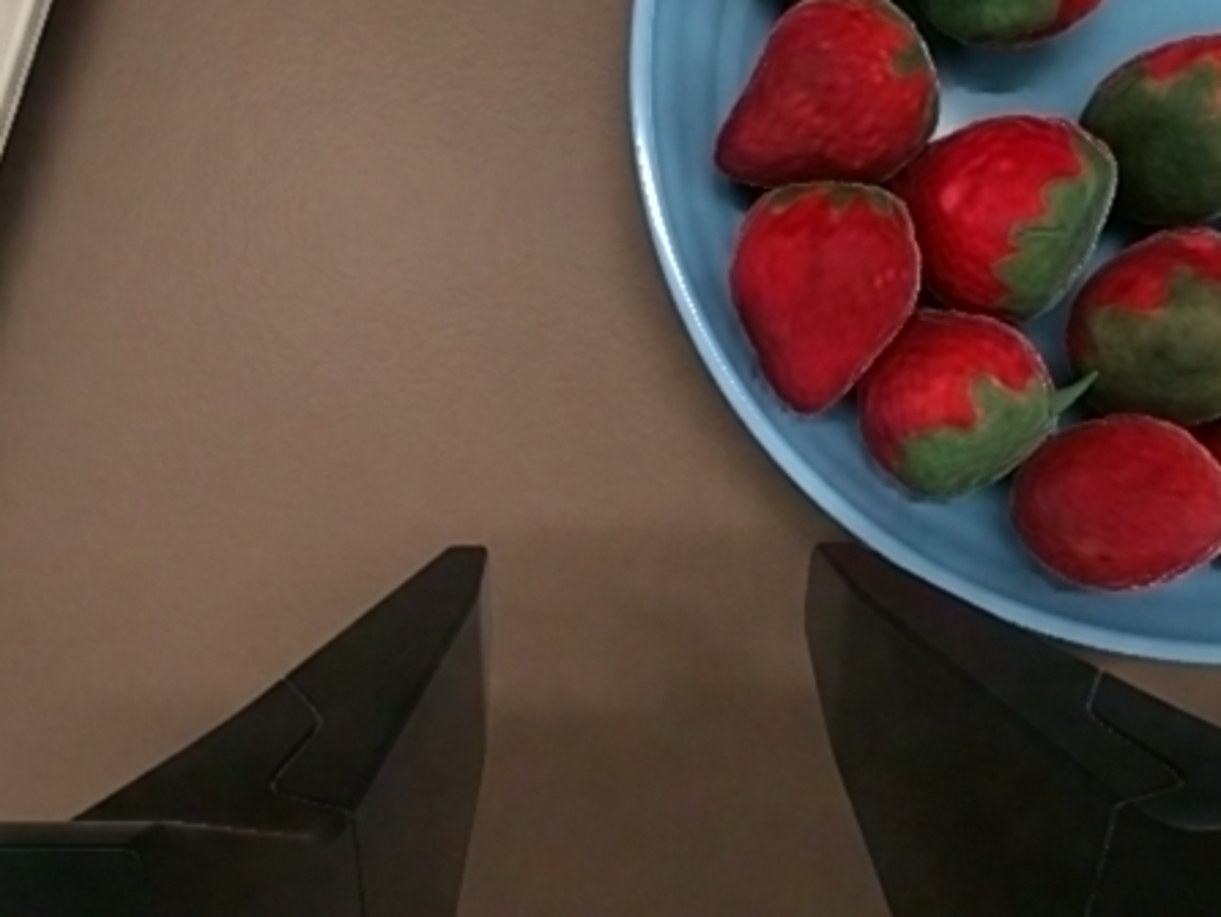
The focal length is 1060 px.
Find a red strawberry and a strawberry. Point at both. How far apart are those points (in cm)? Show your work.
Red strawberry: pixel (1145, 535), depth: about 16.5 cm
Strawberry: pixel (923, 406), depth: about 17.2 cm
Gap in the image plane: about 3.8 cm
Depth gap = 17.2 - 16.5 = 0.7 cm
Distance = sqrt(gap in the image plane^2 + depth gap^2) = sqrt(3.8^2 + 0.7^2) = 3.9 cm
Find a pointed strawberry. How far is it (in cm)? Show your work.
Pixel: (877, 91)
Edge pixels: (742, 92), (938, 86)
Span in pixels = sqrt((938 - 742)^2 + (92 - 86)^2) = 196 px
True span: about 3.1 cm
Distance from the camera = focal length * true span / span in pixels = 1060 * 3.1 / 196 = 16.8 cm
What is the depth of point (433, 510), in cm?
21.8
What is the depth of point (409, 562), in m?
0.219
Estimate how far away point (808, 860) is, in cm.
21.6
